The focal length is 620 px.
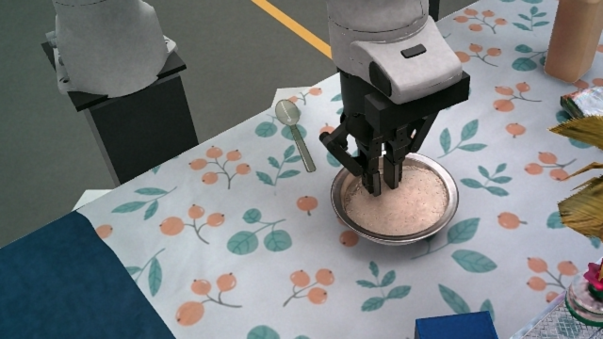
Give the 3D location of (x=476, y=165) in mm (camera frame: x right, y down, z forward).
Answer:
(208, -5, 734)

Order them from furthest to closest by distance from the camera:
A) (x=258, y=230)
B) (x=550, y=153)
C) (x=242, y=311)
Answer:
(x=550, y=153) > (x=258, y=230) > (x=242, y=311)

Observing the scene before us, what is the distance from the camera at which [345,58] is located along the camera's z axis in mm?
541

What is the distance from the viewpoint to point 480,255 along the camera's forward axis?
0.64 m

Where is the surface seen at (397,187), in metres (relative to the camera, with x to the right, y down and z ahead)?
(0.106, 0.020, 0.682)

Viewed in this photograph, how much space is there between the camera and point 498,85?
2.741 feet

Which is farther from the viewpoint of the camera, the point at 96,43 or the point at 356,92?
the point at 96,43

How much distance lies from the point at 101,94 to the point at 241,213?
0.32 metres

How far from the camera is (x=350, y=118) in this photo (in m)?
0.59

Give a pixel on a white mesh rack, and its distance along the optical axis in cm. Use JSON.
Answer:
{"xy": [554, 303], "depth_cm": 46.0}

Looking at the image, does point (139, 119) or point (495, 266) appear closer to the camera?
point (495, 266)

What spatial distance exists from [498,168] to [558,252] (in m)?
0.13

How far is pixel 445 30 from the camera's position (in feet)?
3.08

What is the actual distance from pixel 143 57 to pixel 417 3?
49.8cm

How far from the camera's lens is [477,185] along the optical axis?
711mm

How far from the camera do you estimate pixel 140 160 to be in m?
0.97

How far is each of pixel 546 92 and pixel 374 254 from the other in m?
0.35

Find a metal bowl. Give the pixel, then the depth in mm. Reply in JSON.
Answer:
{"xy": [339, 200], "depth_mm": 663}

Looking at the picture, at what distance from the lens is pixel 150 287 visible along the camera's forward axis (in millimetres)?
647
